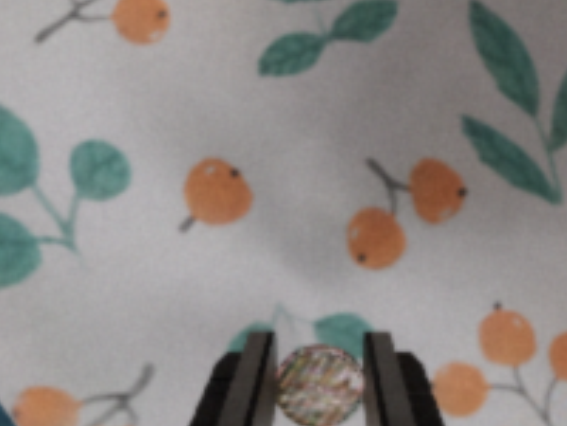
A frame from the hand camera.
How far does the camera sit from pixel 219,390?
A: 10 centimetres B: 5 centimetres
A
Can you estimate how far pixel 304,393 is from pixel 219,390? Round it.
3 centimetres.
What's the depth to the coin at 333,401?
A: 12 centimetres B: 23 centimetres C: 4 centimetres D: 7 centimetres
A
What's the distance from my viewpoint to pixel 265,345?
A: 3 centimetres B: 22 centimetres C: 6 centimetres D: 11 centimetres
D
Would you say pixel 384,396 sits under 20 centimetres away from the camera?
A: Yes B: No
A
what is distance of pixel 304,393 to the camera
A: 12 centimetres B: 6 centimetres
A
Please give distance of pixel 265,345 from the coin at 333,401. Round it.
3 centimetres.
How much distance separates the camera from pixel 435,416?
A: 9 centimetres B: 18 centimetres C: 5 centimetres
A
